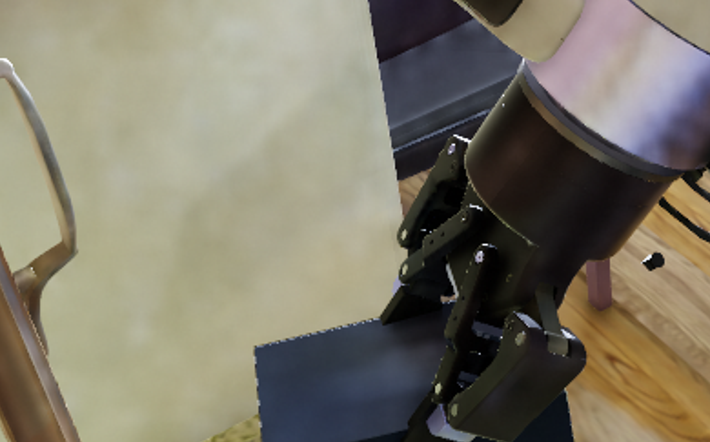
Input: Which is the closer of the two, the surface at (386, 346) or the surface at (199, 251)?
Output: Looks like the surface at (386, 346).
Input: Which is the closer of the two, the surface at (659, 430) or the surface at (612, 142)?
Output: Looks like the surface at (612, 142).
Input: Which is the closer of the two, the surface at (419, 155) or the surface at (472, 319)?
Output: Looks like the surface at (472, 319).
Input: Calculate the distance from the surface at (659, 430) to the surface at (419, 155). Round it.
Output: My estimate is 0.62 m.
